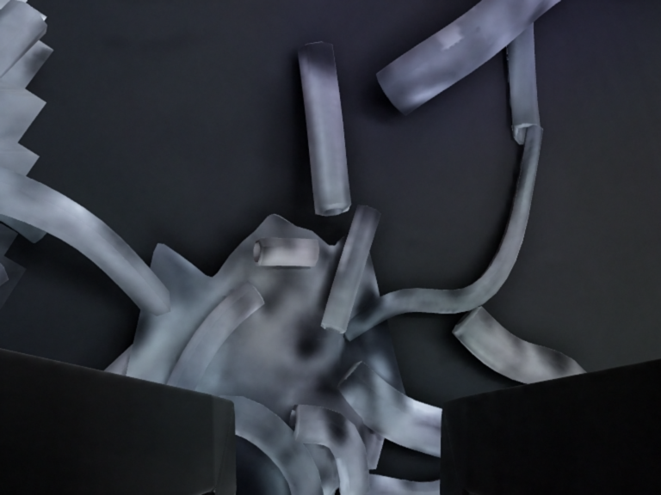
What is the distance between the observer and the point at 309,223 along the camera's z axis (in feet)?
0.561

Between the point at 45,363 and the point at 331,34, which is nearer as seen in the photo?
the point at 45,363

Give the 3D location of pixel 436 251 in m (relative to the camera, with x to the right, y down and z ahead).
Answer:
(0.027, 0.001, 0.175)

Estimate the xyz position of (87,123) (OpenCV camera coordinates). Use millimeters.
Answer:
(-59, -30, 166)

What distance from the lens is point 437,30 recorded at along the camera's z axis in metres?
0.180

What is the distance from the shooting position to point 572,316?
0.178m

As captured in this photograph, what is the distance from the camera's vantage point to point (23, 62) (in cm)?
16.0

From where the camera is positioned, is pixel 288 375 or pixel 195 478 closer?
pixel 195 478

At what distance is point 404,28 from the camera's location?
17.9cm

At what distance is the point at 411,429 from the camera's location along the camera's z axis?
0.159m

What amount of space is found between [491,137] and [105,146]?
0.321ft

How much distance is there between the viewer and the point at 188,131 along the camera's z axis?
0.555 feet

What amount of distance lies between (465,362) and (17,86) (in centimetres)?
12.8

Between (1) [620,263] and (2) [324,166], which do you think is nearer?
(2) [324,166]

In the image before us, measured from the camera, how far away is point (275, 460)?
0.151 metres

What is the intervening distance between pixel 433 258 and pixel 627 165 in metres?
0.060

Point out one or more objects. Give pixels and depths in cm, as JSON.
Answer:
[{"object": "long curved strip", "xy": [429, 70], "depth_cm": 16.3}]
